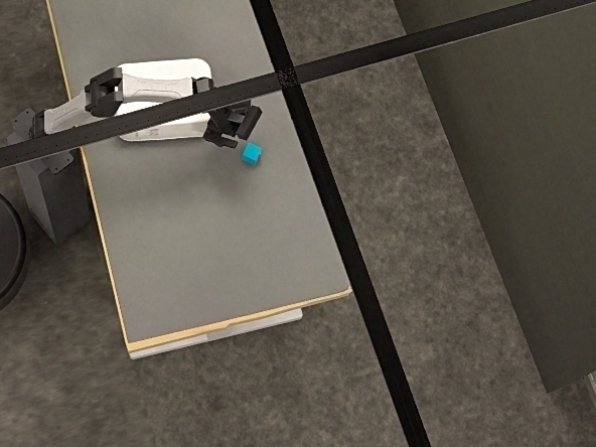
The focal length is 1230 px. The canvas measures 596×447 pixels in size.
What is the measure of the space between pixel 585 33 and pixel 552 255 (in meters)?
0.844

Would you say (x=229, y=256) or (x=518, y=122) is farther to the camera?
(x=518, y=122)

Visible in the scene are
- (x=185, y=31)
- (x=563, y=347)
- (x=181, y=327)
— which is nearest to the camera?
(x=181, y=327)

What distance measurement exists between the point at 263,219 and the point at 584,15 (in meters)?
0.990

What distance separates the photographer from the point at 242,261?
3312 mm

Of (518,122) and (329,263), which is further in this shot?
(518,122)

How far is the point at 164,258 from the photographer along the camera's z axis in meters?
3.288

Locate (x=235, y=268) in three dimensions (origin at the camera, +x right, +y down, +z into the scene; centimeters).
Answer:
(-17.0, 12.1, 330.4)

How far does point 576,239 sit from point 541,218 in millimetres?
217

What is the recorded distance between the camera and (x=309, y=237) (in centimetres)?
335.2

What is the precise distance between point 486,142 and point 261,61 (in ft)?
2.893

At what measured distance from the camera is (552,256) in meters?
3.723

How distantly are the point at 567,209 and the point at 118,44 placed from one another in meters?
1.355

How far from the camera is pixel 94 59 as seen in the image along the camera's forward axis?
11.212 feet

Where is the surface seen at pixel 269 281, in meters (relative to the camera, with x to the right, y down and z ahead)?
(-0.078, 0.156, 3.306)

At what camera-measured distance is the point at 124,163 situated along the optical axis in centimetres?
334.6

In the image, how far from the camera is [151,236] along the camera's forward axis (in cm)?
330.1

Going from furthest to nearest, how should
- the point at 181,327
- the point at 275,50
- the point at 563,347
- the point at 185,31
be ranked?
the point at 563,347 > the point at 185,31 > the point at 181,327 > the point at 275,50

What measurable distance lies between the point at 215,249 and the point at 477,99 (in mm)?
1105

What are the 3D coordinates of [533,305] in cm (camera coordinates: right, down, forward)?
(75.3, 26.3, 399.3)

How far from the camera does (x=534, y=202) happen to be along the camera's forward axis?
12.255 feet

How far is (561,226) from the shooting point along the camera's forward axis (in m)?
3.593

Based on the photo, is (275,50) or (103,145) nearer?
(275,50)
